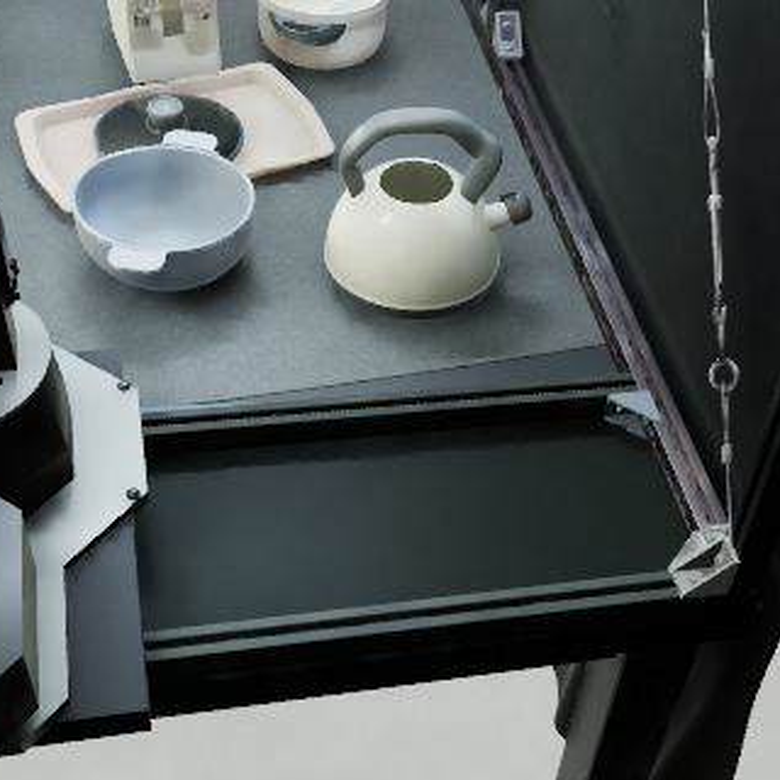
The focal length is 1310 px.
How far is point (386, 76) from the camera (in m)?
1.112
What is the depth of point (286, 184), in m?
1.003
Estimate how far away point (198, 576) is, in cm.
75.3
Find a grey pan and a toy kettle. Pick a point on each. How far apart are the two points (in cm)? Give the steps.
Grey pan: pixel (147, 201), depth ~ 94.8 cm
Toy kettle: pixel (415, 225), depth ~ 87.4 cm
Offset in the image plane ~ 19.8 cm
Depth offset = 94.8 - 87.4 = 7.4 cm
Total distance = sqrt(offset in the image plane**2 + depth offset**2) = sqrt(19.8**2 + 7.4**2) = 21.1 cm
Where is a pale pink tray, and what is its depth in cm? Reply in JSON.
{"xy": [266, 149], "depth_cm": 102.6}
